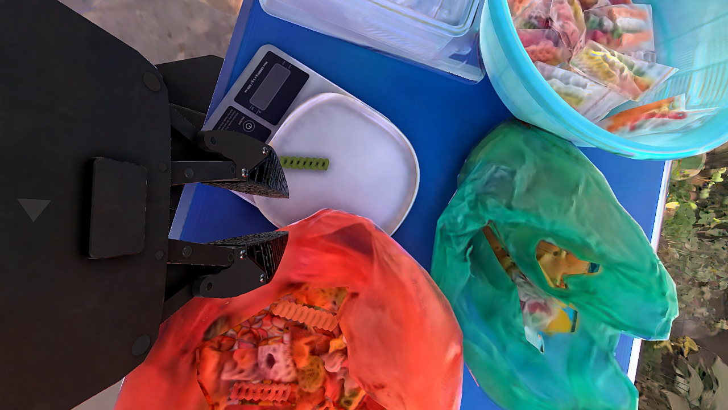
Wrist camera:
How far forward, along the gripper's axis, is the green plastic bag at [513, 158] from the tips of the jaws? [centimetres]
I'd say 9.6 centimetres.
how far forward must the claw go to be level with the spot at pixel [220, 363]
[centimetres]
2.1 centimetres more.
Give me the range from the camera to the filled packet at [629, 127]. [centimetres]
The filled packet at [629, 127] sits about 27.7 centimetres away.
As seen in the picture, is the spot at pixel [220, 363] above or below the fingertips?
In the picture, the spot at pixel [220, 363] is below the fingertips.
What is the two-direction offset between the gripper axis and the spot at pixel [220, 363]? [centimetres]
In the gripper's own frame, pointing the fingers straight at the spot at pixel [220, 363] calls for a shift of 6.7 centimetres to the left and 13.2 centimetres down.
